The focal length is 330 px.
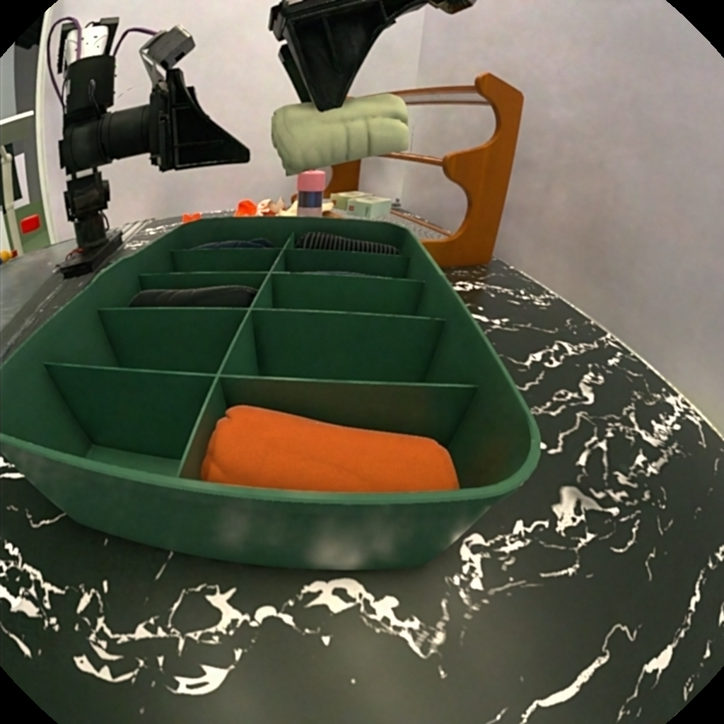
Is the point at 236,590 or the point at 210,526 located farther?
the point at 236,590

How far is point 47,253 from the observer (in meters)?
0.504

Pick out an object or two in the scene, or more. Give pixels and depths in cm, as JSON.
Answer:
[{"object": "pale green rolled cloth", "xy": [360, 131], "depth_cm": 18.4}, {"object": "wooden rack", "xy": [490, 177], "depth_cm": 41.2}, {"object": "small pale green box", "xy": [369, 206], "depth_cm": 59.5}]

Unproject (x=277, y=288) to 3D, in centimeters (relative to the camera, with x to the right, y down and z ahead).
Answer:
(-6.2, -5.4, 22.9)

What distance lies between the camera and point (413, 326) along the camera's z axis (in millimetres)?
187

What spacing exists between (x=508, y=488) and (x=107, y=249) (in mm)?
678

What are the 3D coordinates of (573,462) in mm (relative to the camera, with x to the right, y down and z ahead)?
(150, 71, 190)

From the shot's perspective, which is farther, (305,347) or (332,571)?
(305,347)

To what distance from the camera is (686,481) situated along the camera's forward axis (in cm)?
16.7

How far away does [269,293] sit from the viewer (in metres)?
0.220

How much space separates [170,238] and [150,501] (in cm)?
26.6

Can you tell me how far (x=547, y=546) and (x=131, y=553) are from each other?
0.221 m

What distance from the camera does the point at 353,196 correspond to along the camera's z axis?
65.7cm

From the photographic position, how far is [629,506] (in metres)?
0.157

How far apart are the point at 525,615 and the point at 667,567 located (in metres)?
0.121

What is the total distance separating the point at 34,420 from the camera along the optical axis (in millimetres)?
108

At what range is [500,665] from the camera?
90 mm

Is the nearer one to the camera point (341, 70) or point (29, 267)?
point (341, 70)
